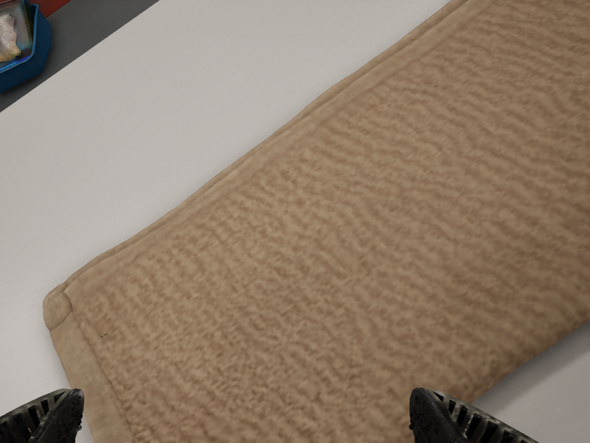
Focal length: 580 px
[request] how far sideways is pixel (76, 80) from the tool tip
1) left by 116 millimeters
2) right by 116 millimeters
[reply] 1
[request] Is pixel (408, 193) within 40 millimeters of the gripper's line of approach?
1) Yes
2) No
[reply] 2
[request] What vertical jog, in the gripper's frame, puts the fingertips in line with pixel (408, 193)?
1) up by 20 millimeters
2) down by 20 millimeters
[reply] 2
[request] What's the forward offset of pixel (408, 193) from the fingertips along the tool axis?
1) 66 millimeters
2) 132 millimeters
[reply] 2
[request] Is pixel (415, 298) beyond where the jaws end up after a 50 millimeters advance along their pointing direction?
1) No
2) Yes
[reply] 2
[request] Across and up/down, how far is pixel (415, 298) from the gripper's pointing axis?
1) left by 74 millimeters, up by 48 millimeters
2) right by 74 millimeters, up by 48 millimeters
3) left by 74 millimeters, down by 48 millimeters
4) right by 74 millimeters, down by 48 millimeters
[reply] 4
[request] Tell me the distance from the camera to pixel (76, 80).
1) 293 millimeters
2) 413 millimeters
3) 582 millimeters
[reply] 2
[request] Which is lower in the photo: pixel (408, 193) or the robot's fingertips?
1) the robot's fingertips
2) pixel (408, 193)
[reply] 1
